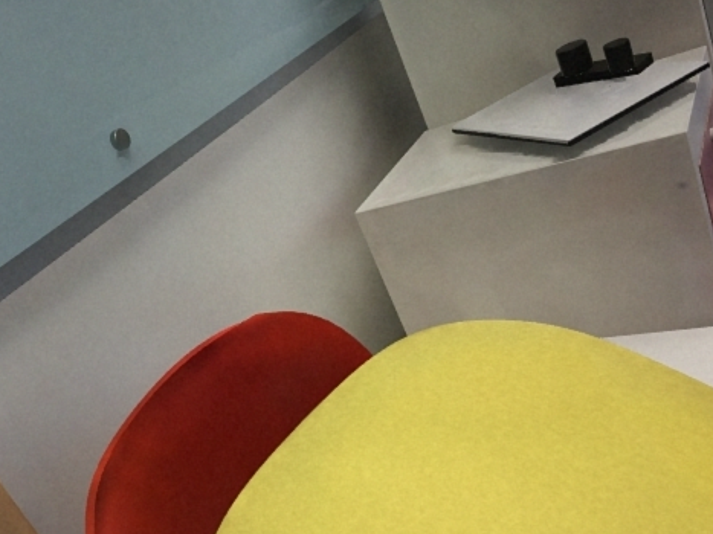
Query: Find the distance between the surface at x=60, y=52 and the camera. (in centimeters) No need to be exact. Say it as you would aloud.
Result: eighty-one centimetres
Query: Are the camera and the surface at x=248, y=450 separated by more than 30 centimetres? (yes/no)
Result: yes
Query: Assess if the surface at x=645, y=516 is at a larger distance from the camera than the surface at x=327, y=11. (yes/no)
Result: no
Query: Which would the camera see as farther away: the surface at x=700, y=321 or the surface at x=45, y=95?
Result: the surface at x=700, y=321
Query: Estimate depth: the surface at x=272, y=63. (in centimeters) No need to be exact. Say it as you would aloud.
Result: one hundred sixteen centimetres
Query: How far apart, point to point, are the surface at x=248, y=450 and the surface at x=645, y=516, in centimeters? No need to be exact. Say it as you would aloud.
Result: forty-five centimetres
